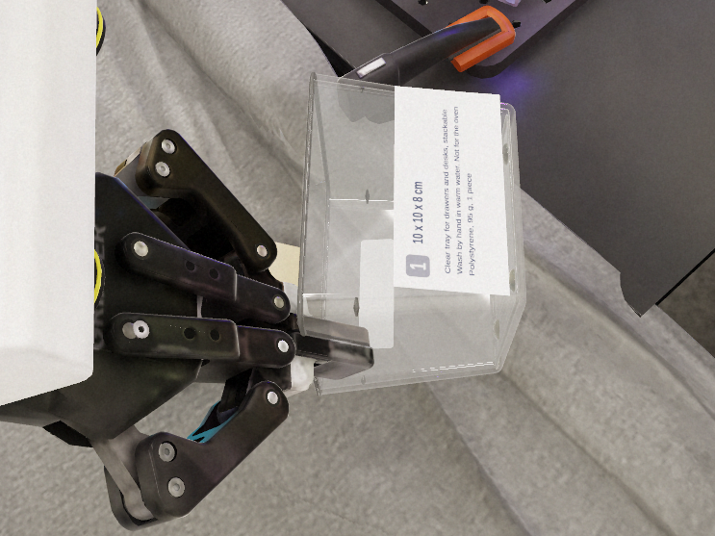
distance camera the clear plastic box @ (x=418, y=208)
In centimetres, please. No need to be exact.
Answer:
31
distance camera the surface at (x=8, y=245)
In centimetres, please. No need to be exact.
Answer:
14
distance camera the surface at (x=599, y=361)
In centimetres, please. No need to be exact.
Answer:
46
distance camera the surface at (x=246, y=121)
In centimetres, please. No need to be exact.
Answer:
54
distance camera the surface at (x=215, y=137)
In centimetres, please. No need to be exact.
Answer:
53
